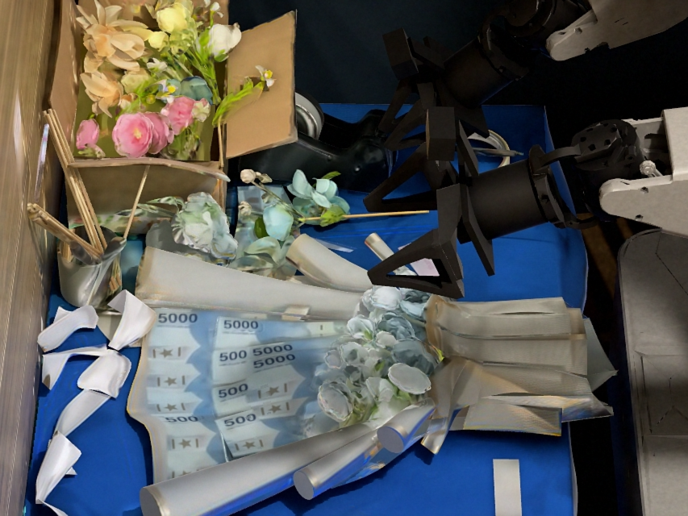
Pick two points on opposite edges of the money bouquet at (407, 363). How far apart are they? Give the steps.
True span ≈ 47.1 cm
Opposite edges: (132, 385), (603, 348)
Span in pixels = √((603 - 132)² + (385 - 348)²) = 472 px
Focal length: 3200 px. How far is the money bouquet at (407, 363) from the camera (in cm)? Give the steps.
Depth = focal length × true span / span in pixels = 3200 × 47.1 / 472 = 319.3 cm
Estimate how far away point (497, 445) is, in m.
3.124
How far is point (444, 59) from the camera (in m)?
3.239
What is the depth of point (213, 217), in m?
3.267
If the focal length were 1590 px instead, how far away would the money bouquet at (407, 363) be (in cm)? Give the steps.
Depth = focal length × true span / span in pixels = 1590 × 47.1 / 472 = 158.7 cm
